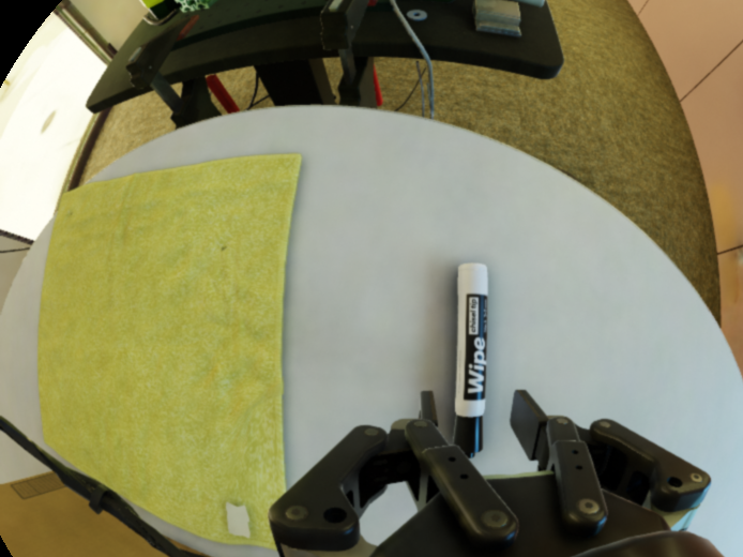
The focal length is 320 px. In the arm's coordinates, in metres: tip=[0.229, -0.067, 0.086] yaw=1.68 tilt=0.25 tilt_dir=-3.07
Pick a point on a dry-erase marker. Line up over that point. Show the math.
Dry-erase marker: at (465, 390)
Spot straight below the gripper: (465, 399)
Gap right in the picture ≈ 0.000 m
Gap up in the picture ≈ 0.005 m
Picture right, in the arm's axes = (cos(yaw), sin(yaw)) = (cos(1.68), sin(1.68)) = (-0.109, 0.994)
Picture up, in the arm's axes = (-sin(yaw), cos(yaw)) = (-0.994, -0.109)
Move = gap right × picture right + gap up × picture up = 0.000 × (-0.109, 0.994) + 0.005 × (-0.994, -0.109) = (-0.005, -0.001) m
Target = tip + move = (0.229, -0.067) + (-0.005, -0.001) = (0.224, -0.068) m
Length of the move = √((-0.005)² + (-0.001)²) = 0.005 m
Lined up before the move (within 0.02 m)? 0.005 < 0.02, so yes
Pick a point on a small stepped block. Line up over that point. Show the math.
Small stepped block: at (506, 14)
Spot straight below the gripper: (465, 399)
Gap right in the picture ≈ 0.045 m
Gap up in the picture ≈ 0.329 m
Picture right, in the arm's axes = (cos(yaw), sin(yaw)) = (cos(1.68), sin(1.68)) = (-0.109, 0.994)
Picture up, in the arm's axes = (-sin(yaw), cos(yaw)) = (-0.994, -0.109)
Move = gap right × picture right + gap up × picture up = 0.045 × (-0.109, 0.994) + 0.329 × (-0.994, -0.109) = (-0.332, 0.009) m
Target = tip + move = (0.229, -0.067) + (-0.332, 0.009) = (-0.103, -0.058) m
Length of the move = √((-0.332)² + 0.009²) = 0.332 m
Lined up before the move (within 0.02 m)? 0.332 ≥ 0.02, so no
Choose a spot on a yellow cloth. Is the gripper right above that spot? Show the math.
Yellow cloth: at (202, 454)
Spot straight below the gripper: (465, 399)
Gap right in the picture ≈ -0.186 m
Gap up in the picture ≈ -0.062 m
Picture right, in the arm's axes = (cos(yaw), sin(yaw)) = (cos(1.68), sin(1.68)) = (-0.109, 0.994)
Picture up, in the arm's axes = (-sin(yaw), cos(yaw)) = (-0.994, -0.109)
Move = gap right × picture right + gap up × picture up = -0.186 × (-0.109, 0.994) + (-0.062) × (-0.994, -0.109) = (0.082, -0.178) m
Target = tip + move = (0.229, -0.067) + (0.082, -0.178) = (0.311, -0.245) m
Length of the move = √(0.082² + (-0.178)²) = 0.196 m
Lined up (within 0.02 m)? 0.196 ≥ 0.02, so no
